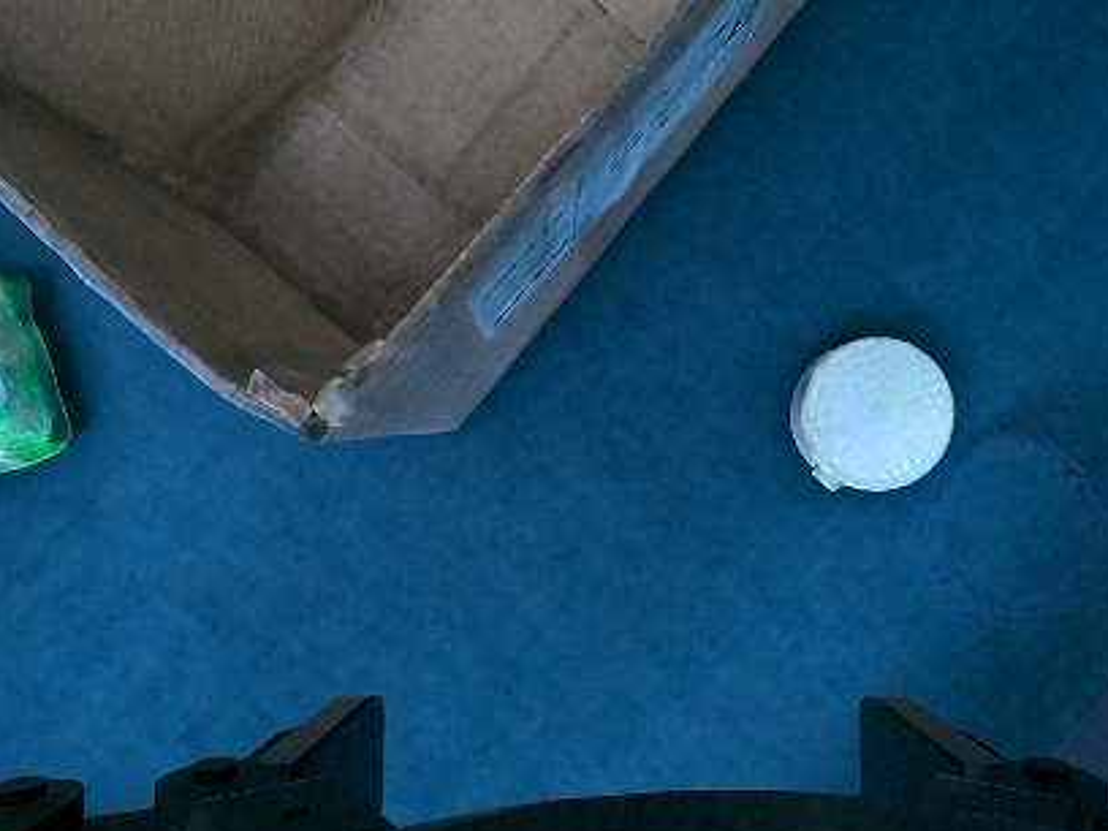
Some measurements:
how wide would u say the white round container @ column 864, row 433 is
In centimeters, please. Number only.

5.7

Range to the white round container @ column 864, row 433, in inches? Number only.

12.0

